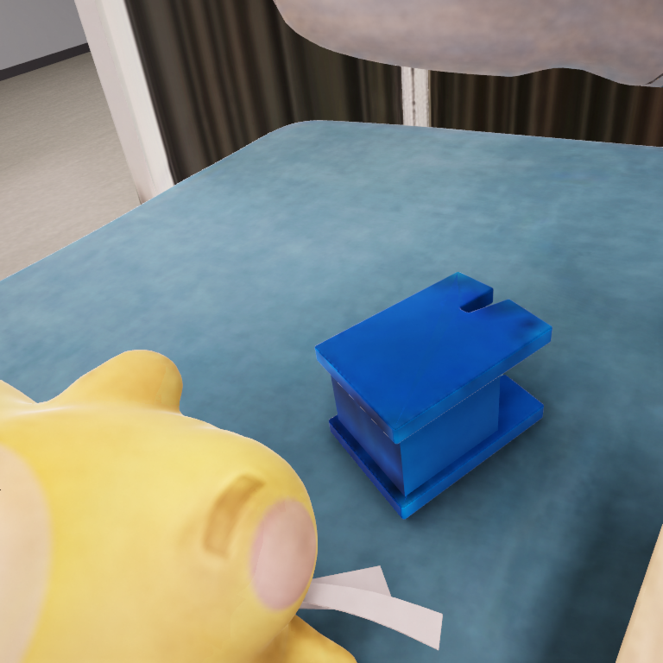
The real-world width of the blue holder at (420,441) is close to 10.5 cm.
